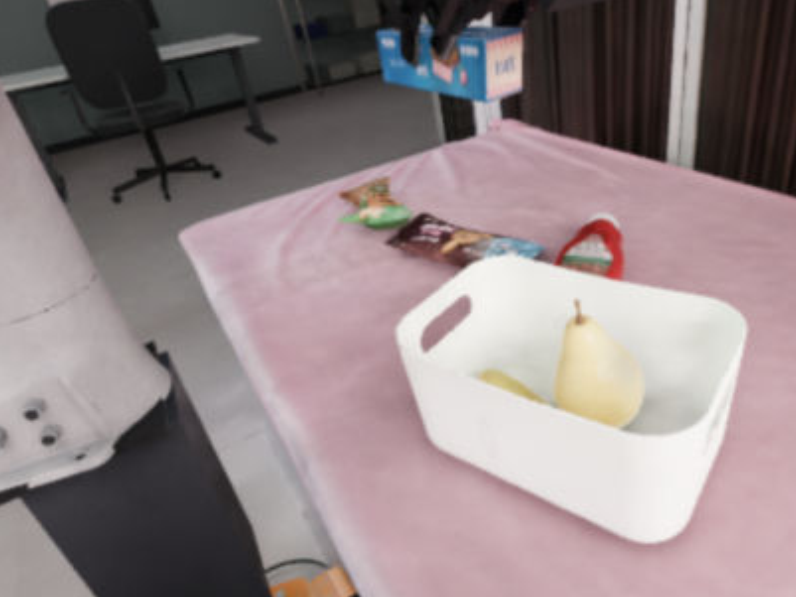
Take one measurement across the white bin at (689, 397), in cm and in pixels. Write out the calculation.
True size ≈ 22.7 cm
Edge pixels: (403, 358), (724, 430)
Size in the image = sqrt((724 - 403)^2 + (430 - 358)^2) = 329 px
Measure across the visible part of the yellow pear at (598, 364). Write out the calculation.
True size ≈ 7.0 cm
Edge pixels: (560, 351), (643, 379)
Size in the image = sqrt((643 - 560)^2 + (379 - 351)^2) = 88 px
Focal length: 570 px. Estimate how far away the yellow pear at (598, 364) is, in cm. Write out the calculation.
Distance from the camera = focal length * true size / size in the image = 570 * 7.0 / 88 = 45.3 cm
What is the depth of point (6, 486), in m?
0.493
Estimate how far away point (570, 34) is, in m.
1.198
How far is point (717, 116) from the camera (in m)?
0.910
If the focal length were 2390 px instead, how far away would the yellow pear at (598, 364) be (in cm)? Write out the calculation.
Distance from the camera = focal length * true size / size in the image = 2390 * 7.0 / 88 = 190.1 cm
